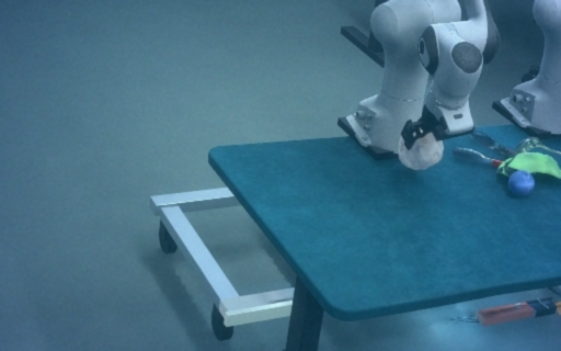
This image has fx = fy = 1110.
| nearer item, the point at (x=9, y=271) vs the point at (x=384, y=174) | point at (x=384, y=174) |
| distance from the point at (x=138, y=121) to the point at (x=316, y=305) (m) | 2.03 |
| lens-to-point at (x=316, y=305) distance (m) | 2.53 |
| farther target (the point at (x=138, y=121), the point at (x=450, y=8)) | point at (x=138, y=121) |
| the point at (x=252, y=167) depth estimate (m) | 2.65 |
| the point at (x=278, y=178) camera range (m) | 2.61 |
